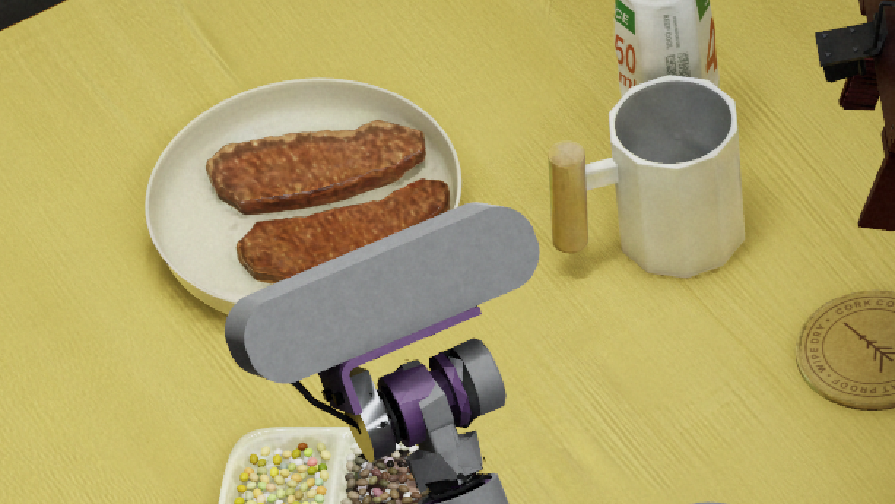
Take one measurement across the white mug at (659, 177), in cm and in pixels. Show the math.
True span ≈ 12.4 cm
Edge pixels: (549, 184), (741, 172)
Apparent span = √((741 - 549)² + (184 - 172)²) = 192 px
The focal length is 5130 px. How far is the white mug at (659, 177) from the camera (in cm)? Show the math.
Depth = focal length · true span / apparent span = 5130 · 12.4 / 192 = 331.3 cm
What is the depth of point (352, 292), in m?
2.50
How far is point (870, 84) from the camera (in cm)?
307.4
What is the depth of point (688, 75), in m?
3.29
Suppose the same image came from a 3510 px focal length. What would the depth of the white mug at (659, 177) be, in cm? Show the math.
Depth = focal length · true span / apparent span = 3510 · 12.4 / 192 = 226.7 cm
